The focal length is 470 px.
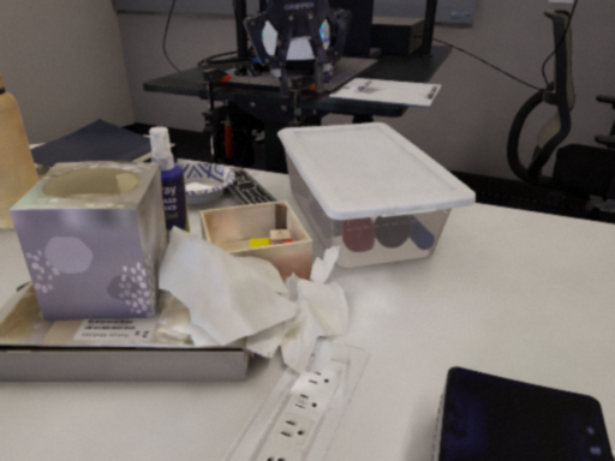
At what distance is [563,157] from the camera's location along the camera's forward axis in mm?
1870

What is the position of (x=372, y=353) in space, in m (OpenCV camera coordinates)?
(0.072, 0.135, 0.514)

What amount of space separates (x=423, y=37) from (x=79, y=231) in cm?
131.1

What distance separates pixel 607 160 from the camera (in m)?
1.84

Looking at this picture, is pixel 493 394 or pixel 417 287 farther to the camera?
pixel 417 287

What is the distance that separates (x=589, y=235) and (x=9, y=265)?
88.3 centimetres

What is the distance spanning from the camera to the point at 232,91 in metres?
1.00

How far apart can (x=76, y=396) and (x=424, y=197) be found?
448mm

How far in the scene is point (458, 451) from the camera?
12.99 inches

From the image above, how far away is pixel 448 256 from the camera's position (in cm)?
69.7

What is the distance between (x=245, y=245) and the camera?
71.2 cm

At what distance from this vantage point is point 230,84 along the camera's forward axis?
1034 millimetres

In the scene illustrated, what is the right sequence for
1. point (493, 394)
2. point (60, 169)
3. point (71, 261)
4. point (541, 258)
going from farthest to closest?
point (541, 258)
point (60, 169)
point (71, 261)
point (493, 394)

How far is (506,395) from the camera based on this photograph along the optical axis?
37.6 cm

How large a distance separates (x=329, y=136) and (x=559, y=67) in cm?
116.4

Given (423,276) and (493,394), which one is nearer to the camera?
(493,394)

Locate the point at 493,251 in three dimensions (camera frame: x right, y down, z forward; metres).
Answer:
(0.282, 0.032, 0.711)
